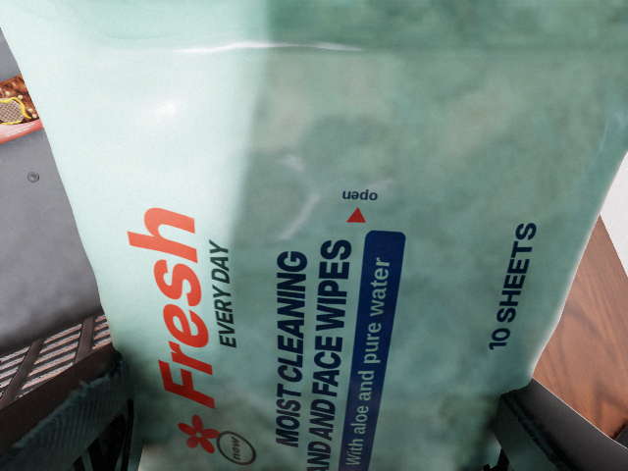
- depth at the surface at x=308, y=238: 61 mm
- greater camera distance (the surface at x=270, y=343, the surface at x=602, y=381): the surface at x=602, y=381
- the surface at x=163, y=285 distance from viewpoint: 69 mm
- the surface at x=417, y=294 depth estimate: 64 mm
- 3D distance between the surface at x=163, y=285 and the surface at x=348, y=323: 25 mm
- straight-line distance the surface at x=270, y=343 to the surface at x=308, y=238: 18 mm
